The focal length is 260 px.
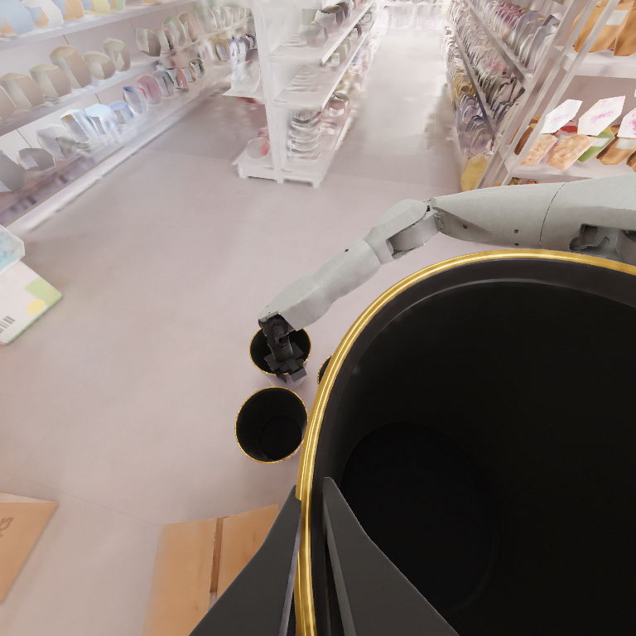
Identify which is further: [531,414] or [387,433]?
[387,433]

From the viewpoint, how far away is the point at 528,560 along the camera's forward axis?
0.793 feet

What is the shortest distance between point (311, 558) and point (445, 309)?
0.145 metres

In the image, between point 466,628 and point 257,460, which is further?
point 257,460

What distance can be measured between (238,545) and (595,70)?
2.210 metres

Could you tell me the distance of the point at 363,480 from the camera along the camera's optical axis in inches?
12.28

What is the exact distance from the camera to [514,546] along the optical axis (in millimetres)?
261

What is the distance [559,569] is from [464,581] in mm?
93

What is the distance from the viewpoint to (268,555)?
56 mm

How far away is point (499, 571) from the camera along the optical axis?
10.28 inches

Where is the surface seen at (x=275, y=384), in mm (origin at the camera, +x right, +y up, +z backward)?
(-185, -289, -1137)

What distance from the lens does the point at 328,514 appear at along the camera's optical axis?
6.9 cm

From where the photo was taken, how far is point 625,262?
0.398 metres

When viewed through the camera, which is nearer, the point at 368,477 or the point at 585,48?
the point at 368,477

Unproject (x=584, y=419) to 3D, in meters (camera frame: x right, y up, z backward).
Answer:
(0.202, -0.077, -0.199)

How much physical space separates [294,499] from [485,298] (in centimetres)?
15.9

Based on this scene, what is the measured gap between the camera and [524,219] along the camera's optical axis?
0.451 metres

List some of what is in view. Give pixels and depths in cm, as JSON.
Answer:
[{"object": "waste bin", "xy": [262, 417], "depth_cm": 107.9}]
